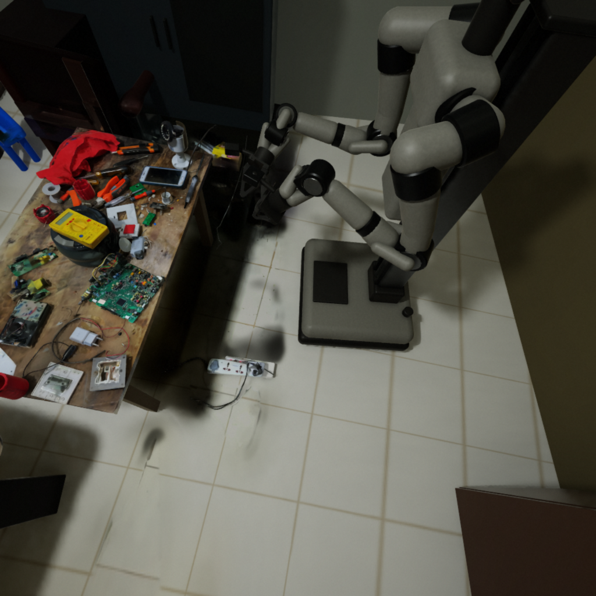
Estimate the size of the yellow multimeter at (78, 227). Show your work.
Physical size ≈ 13.7 cm
Opposite edges: (57, 217), (102, 239)
Size in the image = √((102 - 57)² + (239 - 217)²) = 50 px
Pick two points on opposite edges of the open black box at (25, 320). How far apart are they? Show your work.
Physical size ≈ 13.2 cm
Opposite edges: (13, 345), (36, 300)
Size in the image = √((36 - 13)² + (345 - 300)²) = 51 px
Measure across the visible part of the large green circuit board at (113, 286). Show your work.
Physical size ≈ 17.5 cm
Opposite edges: (92, 275), (147, 304)
Size in the image = √((147 - 92)² + (304 - 275)²) = 62 px
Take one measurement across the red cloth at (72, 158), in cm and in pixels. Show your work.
Physical size ≈ 27.1 cm
Opposite edges: (47, 179), (106, 132)
Size in the image = √((106 - 47)² + (179 - 132)²) = 75 px
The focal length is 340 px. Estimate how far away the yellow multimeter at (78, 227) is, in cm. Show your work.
Distance = focal length × physical size / size in the image = 340 × 13.7 / 50 = 93.2 cm
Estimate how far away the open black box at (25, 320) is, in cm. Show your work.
Distance = focal length × physical size / size in the image = 340 × 13.2 / 51 = 88.0 cm
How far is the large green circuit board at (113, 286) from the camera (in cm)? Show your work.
Distance = focal length × physical size / size in the image = 340 × 17.5 / 62 = 96.0 cm
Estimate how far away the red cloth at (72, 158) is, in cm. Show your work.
Distance = focal length × physical size / size in the image = 340 × 27.1 / 75 = 122.9 cm
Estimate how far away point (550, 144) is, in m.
1.550
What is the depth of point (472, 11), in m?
0.680
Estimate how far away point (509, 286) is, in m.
1.763
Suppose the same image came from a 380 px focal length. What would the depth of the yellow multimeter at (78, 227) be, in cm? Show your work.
Distance = focal length × physical size / size in the image = 380 × 13.7 / 50 = 104.1 cm
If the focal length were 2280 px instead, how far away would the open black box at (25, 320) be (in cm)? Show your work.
Distance = focal length × physical size / size in the image = 2280 × 13.2 / 51 = 590.1 cm
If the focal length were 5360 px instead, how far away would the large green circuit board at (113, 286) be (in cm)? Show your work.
Distance = focal length × physical size / size in the image = 5360 × 17.5 / 62 = 1512.9 cm
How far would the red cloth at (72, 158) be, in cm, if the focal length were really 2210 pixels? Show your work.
Distance = focal length × physical size / size in the image = 2210 × 27.1 / 75 = 798.5 cm
